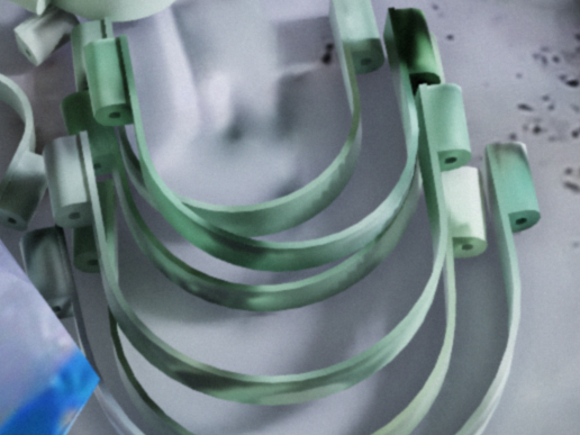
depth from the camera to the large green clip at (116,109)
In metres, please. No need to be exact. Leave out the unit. 1.20
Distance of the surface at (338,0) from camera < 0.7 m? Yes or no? no
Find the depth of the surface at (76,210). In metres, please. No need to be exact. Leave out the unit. 1.18
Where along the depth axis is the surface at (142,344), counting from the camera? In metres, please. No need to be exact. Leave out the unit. 1.16
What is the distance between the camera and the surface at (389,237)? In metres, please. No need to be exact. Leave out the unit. 1.20
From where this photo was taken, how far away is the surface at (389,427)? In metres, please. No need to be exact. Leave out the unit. 1.15
